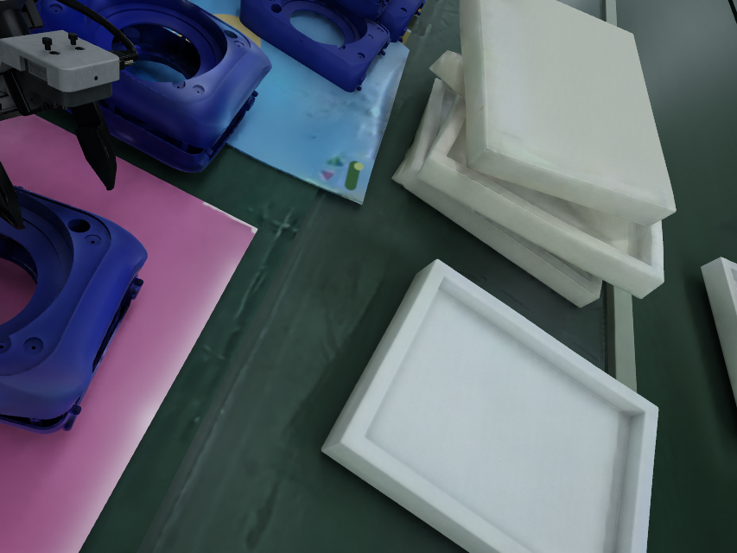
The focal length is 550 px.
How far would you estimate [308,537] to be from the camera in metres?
0.516

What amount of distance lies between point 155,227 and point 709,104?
1.563 metres

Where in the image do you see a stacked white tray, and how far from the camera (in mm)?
(527, 129), 697 mm

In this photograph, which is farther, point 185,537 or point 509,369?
point 509,369

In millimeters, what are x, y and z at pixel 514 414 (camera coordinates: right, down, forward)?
(171, 162, 650)

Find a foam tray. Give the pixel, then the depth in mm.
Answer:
[479,397], 645 mm

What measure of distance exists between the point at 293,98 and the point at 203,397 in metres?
0.471

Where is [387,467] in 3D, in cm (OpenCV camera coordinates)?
(1.8, 18.3, 52.8)

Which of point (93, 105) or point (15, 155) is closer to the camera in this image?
point (93, 105)

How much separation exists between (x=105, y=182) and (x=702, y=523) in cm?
81.8

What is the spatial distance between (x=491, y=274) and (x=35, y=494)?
614mm

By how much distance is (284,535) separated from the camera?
50.7 centimetres

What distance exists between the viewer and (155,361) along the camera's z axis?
52.3 cm

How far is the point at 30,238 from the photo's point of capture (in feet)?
1.477

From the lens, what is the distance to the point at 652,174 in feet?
2.469

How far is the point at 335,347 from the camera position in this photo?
636 mm

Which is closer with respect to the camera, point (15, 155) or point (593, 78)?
point (15, 155)

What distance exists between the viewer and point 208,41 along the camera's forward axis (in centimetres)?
65.6

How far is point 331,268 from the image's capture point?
69.4 cm
